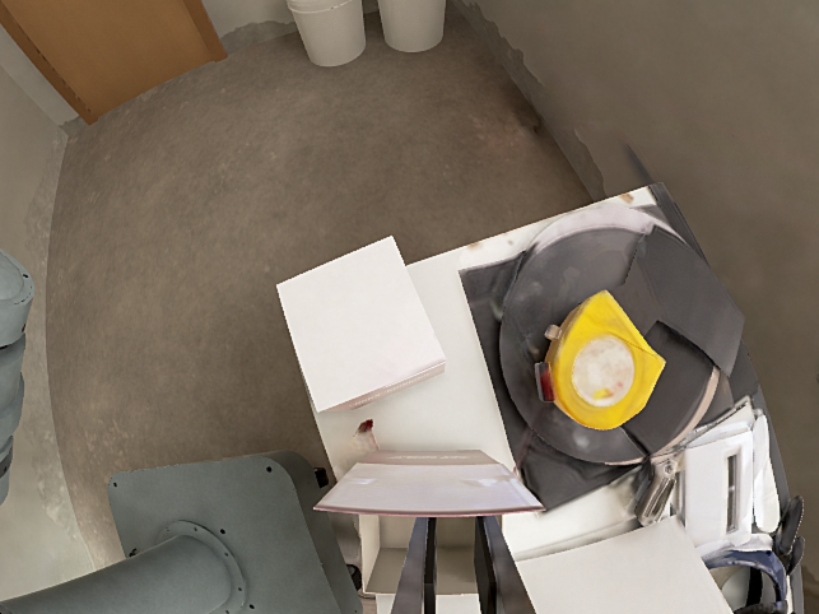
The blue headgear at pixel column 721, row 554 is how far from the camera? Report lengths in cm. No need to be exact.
The depth is 22 centimeters.

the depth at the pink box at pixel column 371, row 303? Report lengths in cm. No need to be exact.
The pink box at pixel column 371, row 303 sits about 23 centimeters away.

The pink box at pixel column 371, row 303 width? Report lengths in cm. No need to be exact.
Just about 8 centimeters.

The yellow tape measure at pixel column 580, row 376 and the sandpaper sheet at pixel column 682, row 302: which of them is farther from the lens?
Looks like the sandpaper sheet.

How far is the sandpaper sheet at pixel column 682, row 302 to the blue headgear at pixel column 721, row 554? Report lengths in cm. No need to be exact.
Approximately 26 centimeters.

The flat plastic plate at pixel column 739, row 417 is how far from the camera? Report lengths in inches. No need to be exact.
Around 11 inches.

